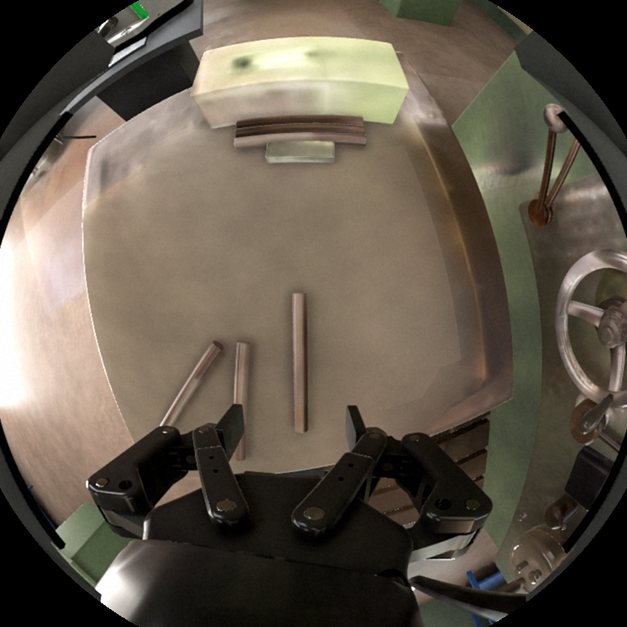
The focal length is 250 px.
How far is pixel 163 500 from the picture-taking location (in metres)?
1.017

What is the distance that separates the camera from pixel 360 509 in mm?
61

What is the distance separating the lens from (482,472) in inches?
32.92

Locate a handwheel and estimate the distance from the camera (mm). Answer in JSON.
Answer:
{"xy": [580, 311], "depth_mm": 202}

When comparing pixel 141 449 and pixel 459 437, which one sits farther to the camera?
pixel 459 437

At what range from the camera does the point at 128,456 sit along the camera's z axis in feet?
0.227

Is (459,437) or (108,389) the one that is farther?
(108,389)

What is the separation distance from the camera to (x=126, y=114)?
0.739 feet

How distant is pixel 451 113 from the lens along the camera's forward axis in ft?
2.753

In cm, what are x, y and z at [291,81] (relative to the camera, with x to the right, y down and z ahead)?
(-1.8, -19.0, 13.9)

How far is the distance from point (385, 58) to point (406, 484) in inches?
12.44

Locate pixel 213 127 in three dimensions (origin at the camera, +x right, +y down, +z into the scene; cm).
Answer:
(-10.5, -19.4, 19.3)

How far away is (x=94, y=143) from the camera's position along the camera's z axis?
2.817ft

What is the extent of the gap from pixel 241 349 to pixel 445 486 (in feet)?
0.581

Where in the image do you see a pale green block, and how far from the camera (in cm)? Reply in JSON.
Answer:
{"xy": [220, 74], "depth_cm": 13.5}

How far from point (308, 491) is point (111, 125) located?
6.378 ft

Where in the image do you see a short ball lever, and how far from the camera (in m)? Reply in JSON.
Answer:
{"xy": [540, 218], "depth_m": 0.249}

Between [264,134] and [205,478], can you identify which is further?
[264,134]

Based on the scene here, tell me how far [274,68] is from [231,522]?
0.918ft

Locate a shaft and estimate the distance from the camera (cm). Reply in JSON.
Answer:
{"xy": [297, 309], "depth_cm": 19.7}

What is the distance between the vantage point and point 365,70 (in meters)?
0.134
